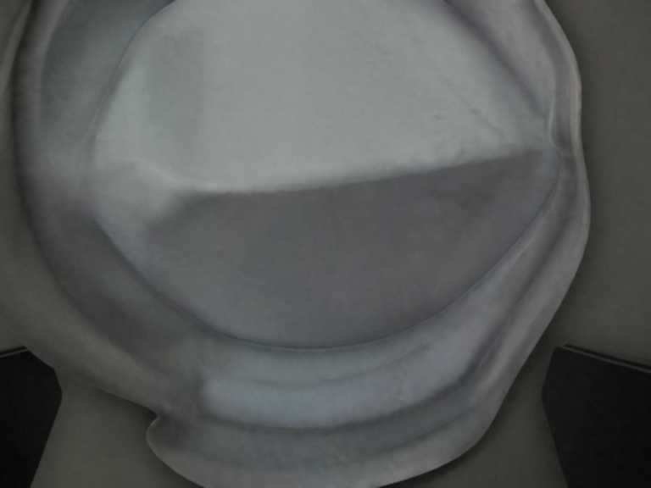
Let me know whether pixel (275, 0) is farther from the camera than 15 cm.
No
